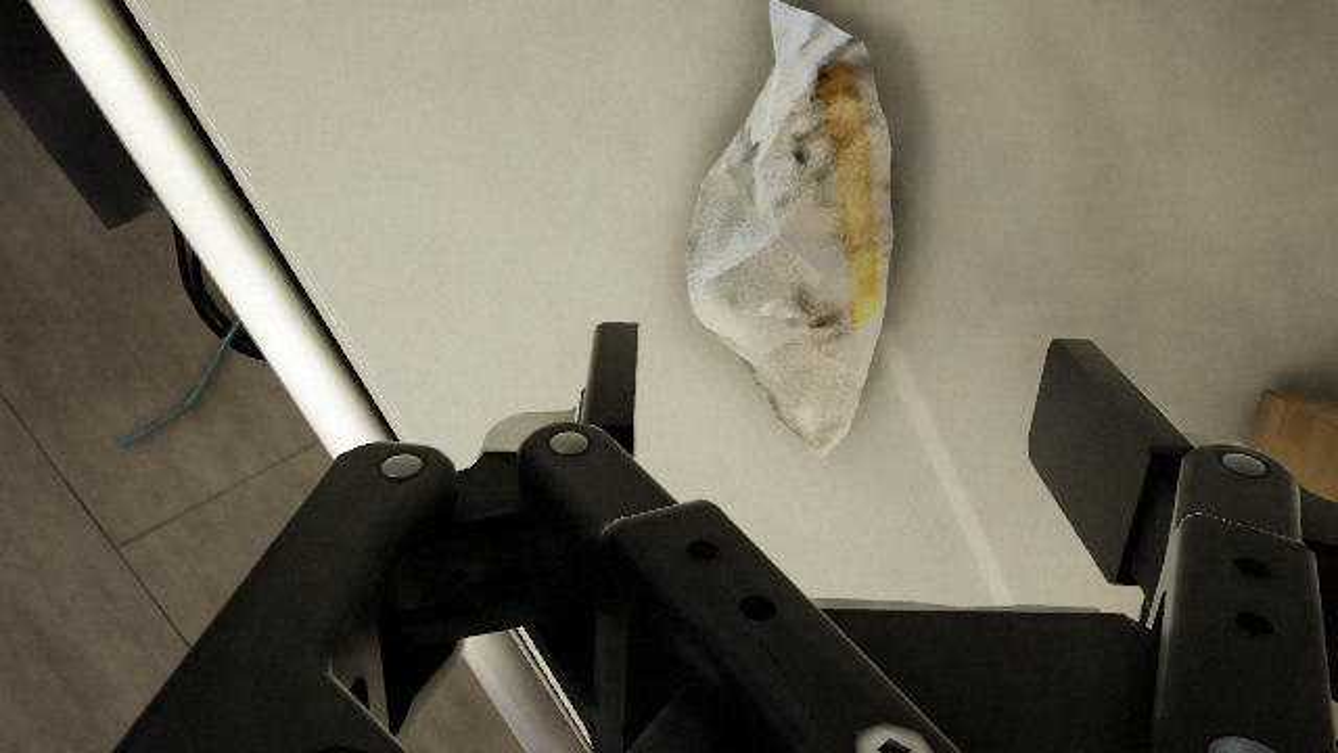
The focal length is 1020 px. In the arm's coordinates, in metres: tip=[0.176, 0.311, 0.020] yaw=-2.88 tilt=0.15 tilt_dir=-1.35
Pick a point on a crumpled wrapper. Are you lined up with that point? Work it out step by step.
Crumpled wrapper: at (780, 254)
Going straight down, the gripper lands at: (798, 325)
Gap right in the image: about -0.004 m
Gap up in the image: about 0.015 m
Image right, in the arm's axes = (cos(yaw), sin(yaw)) = (cos(-2.88), sin(-2.88)) = (-0.966, -0.259)
Image up, in the arm's axes = (-sin(yaw), cos(yaw)) = (0.259, -0.966)
Move = gap right * image right + gap up * image up = -0.004 * (-0.966, -0.259) + 0.015 * (0.259, -0.966) = (0.008, -0.013) m
Goal = tip + move = (0.176, 0.311) + (0.008, -0.013) = (0.184, 0.298) m
Distance to move = sqrt(0.008^2 + (-0.013)^2) = 0.015 m
Lined up (within 0.02 m)? 0.015 < 0.02, so yes
